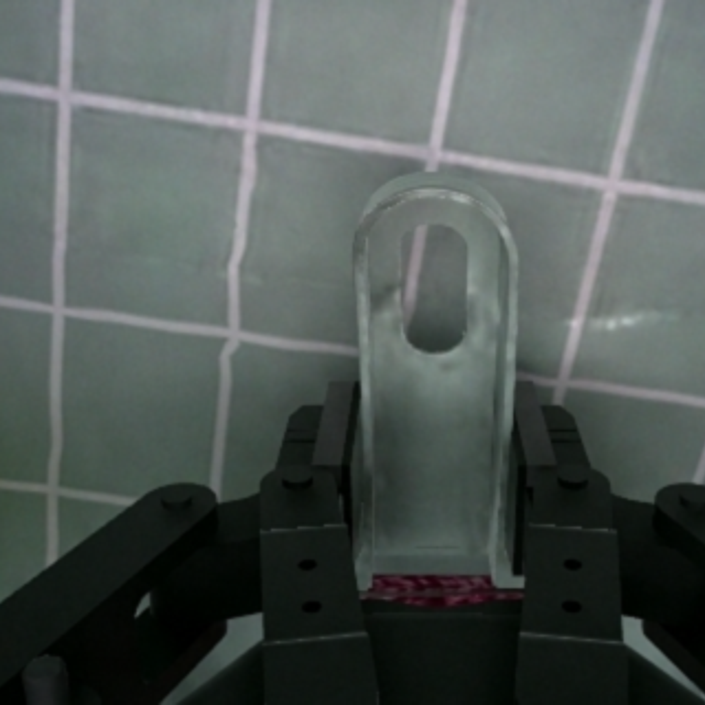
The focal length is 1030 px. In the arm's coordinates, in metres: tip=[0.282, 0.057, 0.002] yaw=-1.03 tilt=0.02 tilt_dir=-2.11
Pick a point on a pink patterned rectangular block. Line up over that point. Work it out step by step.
Pink patterned rectangular block: pixel (417, 578)
Spot straight below the gripper: (426, 362)
Error right in the picture ≈ -0.002 m
Error up in the picture ≈ -0.044 m
Picture right, in the arm's axes = (cos(yaw), sin(yaw)) = (cos(-1.03), sin(-1.03)) = (0.515, -0.857)
Picture up, in the arm's axes = (-sin(yaw), cos(yaw)) = (0.857, 0.515)
Move = error right × picture right + error up × picture up = -0.002 × (0.515, -0.857) + (-0.044) × (0.857, 0.515) = (-0.039, -0.021) m
Target = tip + move = (0.282, 0.057) + (-0.039, -0.021) = (0.243, 0.036) m
Length of the move = √((-0.039)² + (-0.021)²) = 0.044 m
Lined up before moving (within 0.02 m)? 0.044 ≥ 0.02, so no
